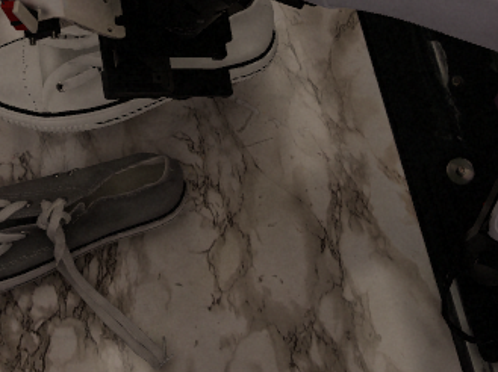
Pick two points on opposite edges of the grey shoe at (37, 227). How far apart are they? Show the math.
Actual size ≈ 8.5 cm
Edges: (27, 181), (48, 274)
Size in the image = √((48 − 27)² + (274 − 181)²) = 95 px
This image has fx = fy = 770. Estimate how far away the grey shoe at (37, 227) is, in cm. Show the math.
Depth = focal length × actual size / size in the image = 770 × 8.5 / 95 = 68.9 cm
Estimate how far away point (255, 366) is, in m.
0.704
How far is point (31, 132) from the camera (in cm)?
72.1
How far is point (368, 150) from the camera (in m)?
0.778
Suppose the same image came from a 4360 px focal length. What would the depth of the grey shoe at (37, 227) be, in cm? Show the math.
Depth = focal length × actual size / size in the image = 4360 × 8.5 / 95 = 390.1 cm
